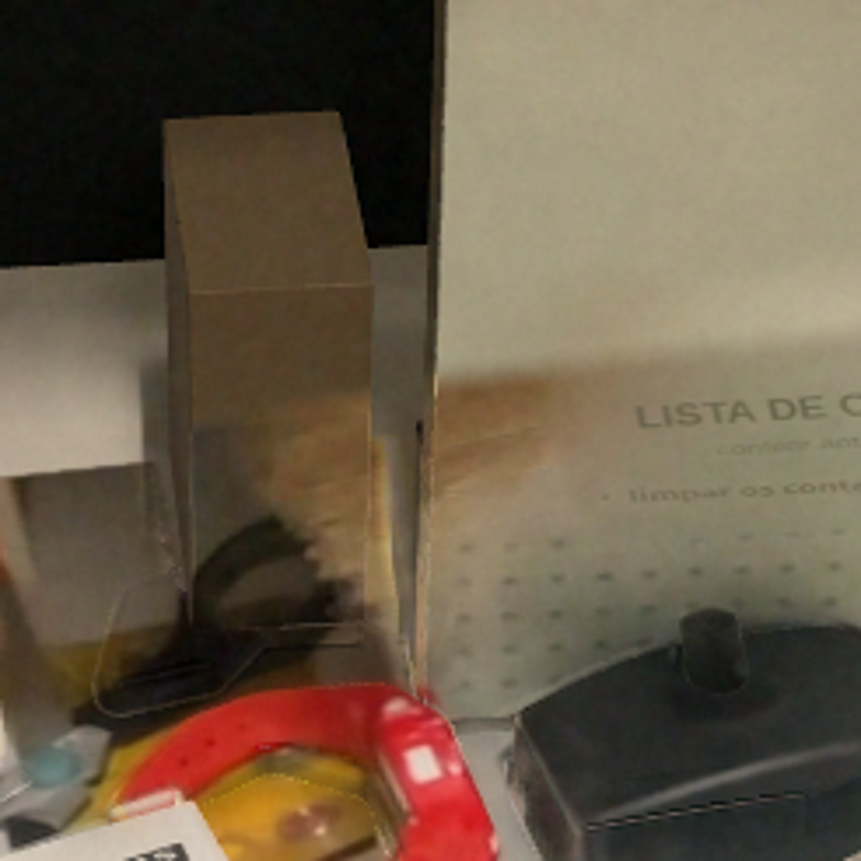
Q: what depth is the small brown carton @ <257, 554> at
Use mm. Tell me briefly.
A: The z-distance from the camera to the small brown carton @ <257, 554> is 780 millimetres.
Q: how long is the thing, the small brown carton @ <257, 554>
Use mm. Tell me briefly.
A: Measured along its longest side, the small brown carton @ <257, 554> is about 98 millimetres.
